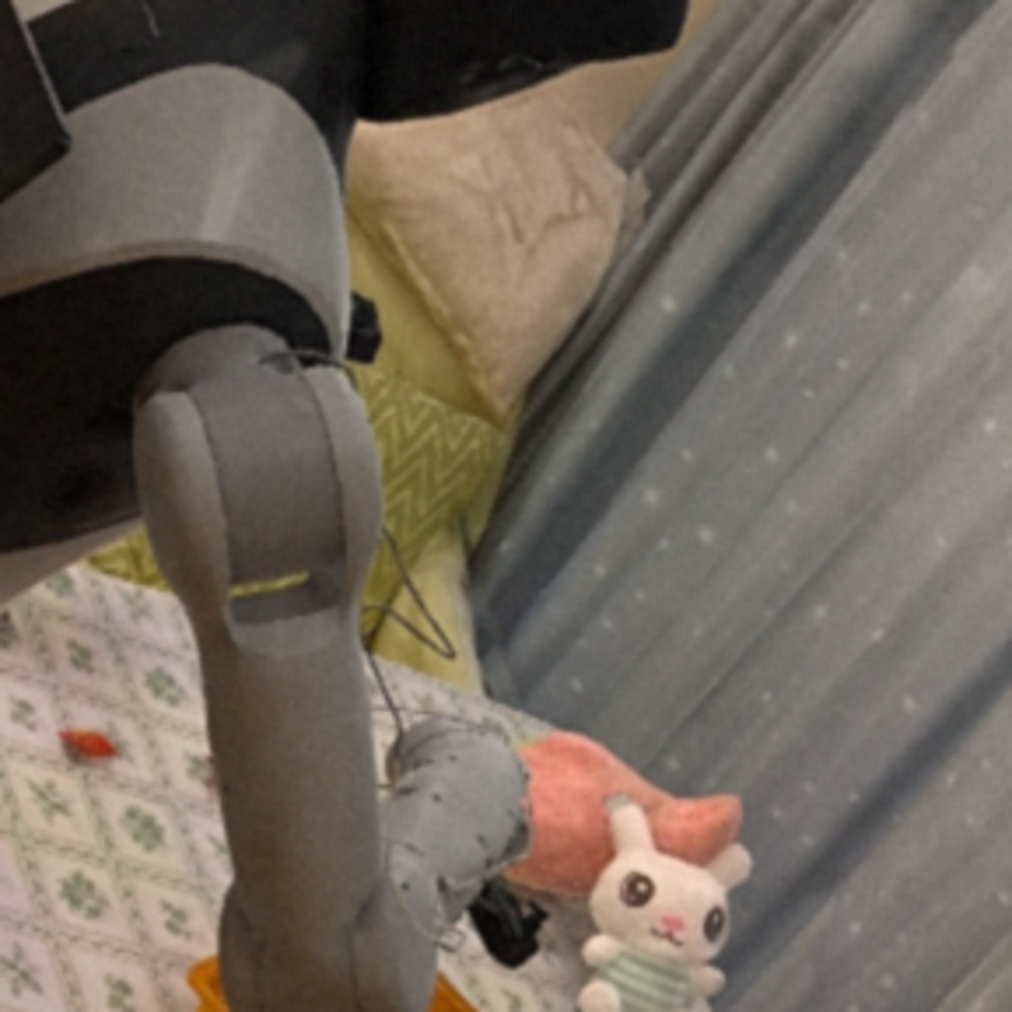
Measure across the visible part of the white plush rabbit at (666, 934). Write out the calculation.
Physical span ≈ 11.3 cm
Opposite edges: (591, 916), (720, 947)
Span in the image = √((720 − 591)² + (947 − 916)²) = 133 px
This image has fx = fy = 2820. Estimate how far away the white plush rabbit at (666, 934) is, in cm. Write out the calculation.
Depth = focal length × physical span / span in the image = 2820 × 11.3 / 133 = 239.6 cm
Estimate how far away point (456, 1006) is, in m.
2.156
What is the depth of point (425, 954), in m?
1.636
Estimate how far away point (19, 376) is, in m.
1.620
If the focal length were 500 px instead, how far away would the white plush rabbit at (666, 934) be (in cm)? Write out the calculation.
Depth = focal length × physical span / span in the image = 500 × 11.3 / 133 = 42.5 cm
